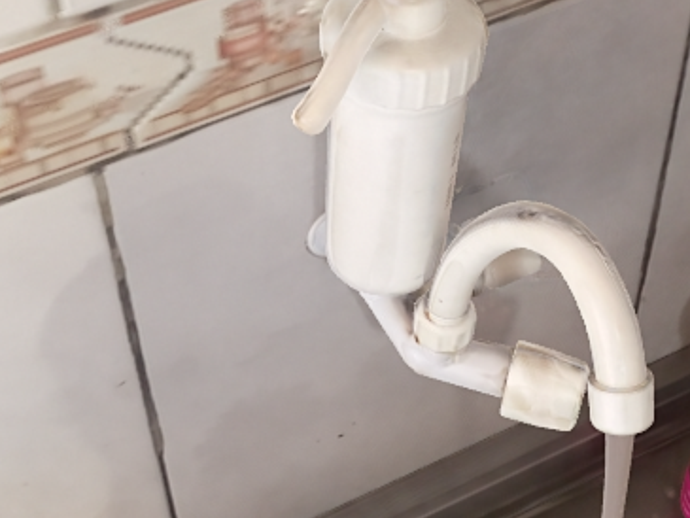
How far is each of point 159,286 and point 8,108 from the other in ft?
0.507

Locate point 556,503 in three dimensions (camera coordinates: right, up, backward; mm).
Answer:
(157, -181, -1025)

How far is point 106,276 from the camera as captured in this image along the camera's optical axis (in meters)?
0.697

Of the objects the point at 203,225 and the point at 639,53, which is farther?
the point at 639,53

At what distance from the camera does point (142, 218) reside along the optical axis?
681mm

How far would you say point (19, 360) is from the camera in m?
0.708

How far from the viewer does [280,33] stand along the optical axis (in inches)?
25.27

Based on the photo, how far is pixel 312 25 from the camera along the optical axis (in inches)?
25.52

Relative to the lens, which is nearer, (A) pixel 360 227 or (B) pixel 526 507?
(A) pixel 360 227

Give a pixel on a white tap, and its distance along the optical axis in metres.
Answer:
(399, 131), 0.606 metres

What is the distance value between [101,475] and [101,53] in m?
0.300

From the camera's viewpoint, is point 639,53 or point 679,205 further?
point 679,205

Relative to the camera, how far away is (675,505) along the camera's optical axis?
1021 mm

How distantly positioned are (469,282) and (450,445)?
36.2cm

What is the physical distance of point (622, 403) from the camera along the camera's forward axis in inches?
20.28

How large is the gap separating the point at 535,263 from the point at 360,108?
0.184 meters

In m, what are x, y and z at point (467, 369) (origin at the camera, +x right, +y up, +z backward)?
(0.061, -0.055, -0.688)

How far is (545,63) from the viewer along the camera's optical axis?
74.6 cm
